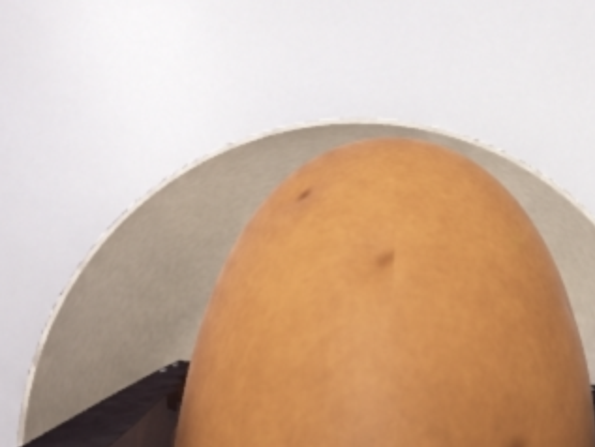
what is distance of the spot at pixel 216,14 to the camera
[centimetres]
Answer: 25.9 cm
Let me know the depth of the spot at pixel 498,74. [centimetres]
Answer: 25.2 cm
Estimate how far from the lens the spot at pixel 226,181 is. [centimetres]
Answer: 20.3 cm
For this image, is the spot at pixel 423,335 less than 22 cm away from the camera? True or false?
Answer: true
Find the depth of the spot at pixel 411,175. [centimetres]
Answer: 12.1 cm
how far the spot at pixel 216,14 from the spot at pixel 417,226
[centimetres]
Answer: 16.3 cm
